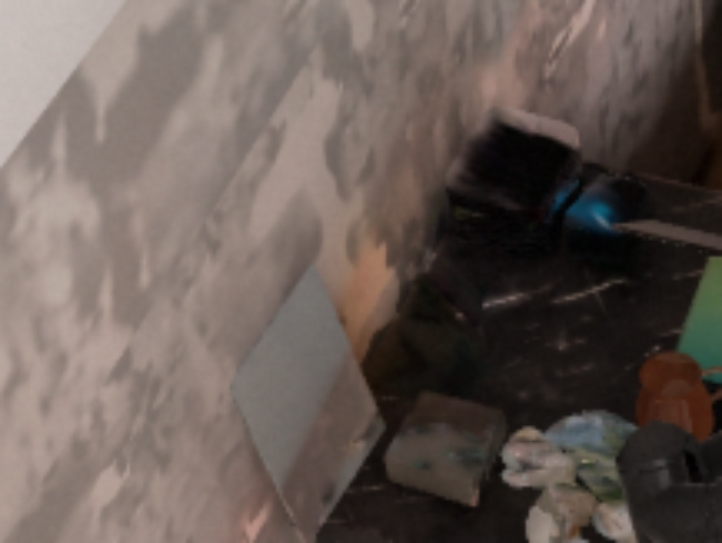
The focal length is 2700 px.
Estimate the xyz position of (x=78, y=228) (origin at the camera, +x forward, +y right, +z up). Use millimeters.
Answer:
(3083, -324, 49)

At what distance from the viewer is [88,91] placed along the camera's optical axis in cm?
303.4

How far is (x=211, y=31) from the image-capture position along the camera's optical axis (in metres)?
3.285

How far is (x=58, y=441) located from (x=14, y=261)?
0.281 metres

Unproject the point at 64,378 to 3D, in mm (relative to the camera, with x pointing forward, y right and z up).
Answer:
(3132, -344, -124)

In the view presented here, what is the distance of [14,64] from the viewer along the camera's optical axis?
9.114ft

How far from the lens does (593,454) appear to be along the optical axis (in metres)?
3.558

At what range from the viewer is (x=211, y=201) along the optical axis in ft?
11.115

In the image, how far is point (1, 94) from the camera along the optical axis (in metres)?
2.768

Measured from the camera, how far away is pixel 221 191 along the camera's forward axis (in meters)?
3.408

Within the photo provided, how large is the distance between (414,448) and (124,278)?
0.725m

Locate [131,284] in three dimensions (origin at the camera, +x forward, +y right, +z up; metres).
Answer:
(3.236, -0.275, -0.016)

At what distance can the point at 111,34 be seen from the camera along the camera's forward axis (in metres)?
3.056

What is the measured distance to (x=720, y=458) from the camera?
313.7 centimetres
